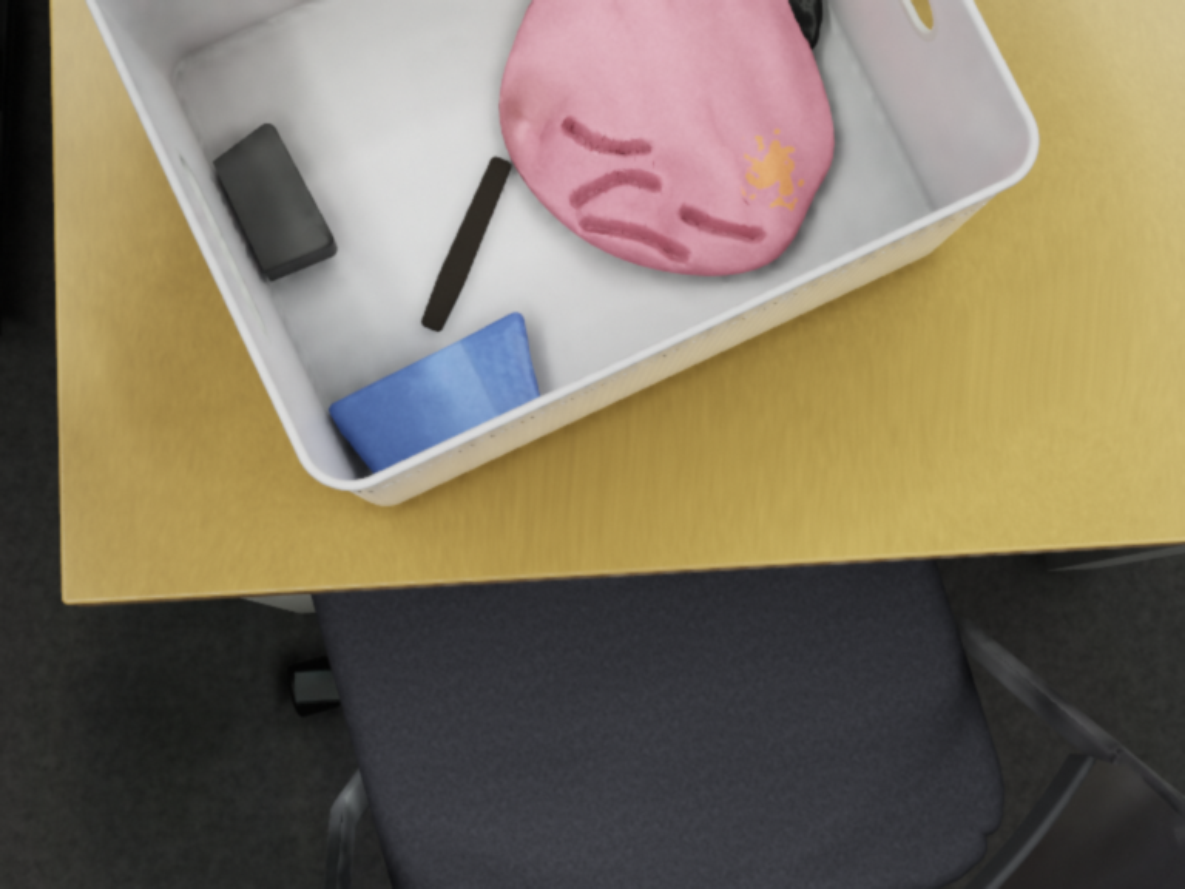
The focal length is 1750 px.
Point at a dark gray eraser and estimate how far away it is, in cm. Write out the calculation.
Position in the image: (256, 196)
Edge pixels: (242, 140), (305, 267)
Apparent size = sqrt((305 - 242)^2 + (267 - 140)^2) = 142 px
Actual size: about 7.5 cm
Distance from the camera = focal length * actual size / apparent size = 1750 * 7.5 / 142 = 92.4 cm
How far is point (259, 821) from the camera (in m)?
1.907
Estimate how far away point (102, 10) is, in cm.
82.0
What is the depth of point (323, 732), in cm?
192.1
